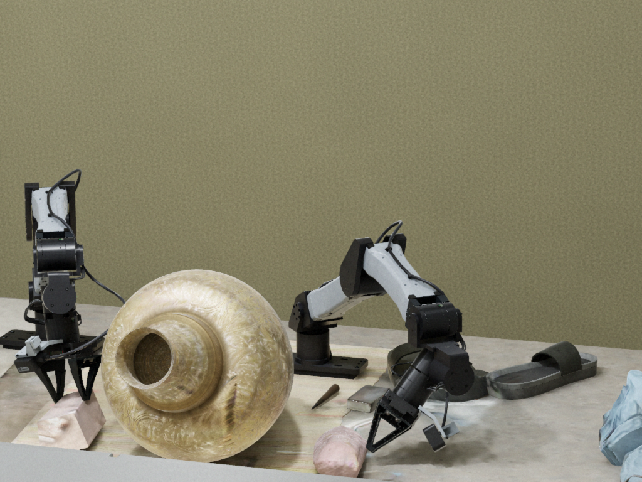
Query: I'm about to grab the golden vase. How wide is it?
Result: roughly 0.32 m
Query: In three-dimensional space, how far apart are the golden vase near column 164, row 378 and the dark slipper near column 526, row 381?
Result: roughly 0.89 m
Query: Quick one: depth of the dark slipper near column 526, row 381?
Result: roughly 4.75 m
